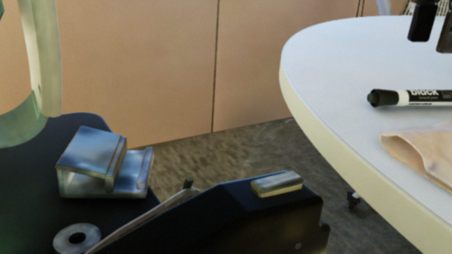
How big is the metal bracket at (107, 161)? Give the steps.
Actual span ≈ 4.9 cm
Endpoints: (57, 161), (152, 162)
Apparent span = √((152 - 57)² + (162 - 161)²) = 95 px
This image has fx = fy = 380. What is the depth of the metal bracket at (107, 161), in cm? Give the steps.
Depth = focal length × actual span / apparent span = 380 × 4.9 / 95 = 19.6 cm
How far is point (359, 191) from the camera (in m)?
0.291
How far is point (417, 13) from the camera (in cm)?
37.6
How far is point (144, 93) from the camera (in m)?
1.624
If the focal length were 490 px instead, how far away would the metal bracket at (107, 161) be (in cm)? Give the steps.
Depth = focal length × actual span / apparent span = 490 × 4.9 / 95 = 25.3 cm
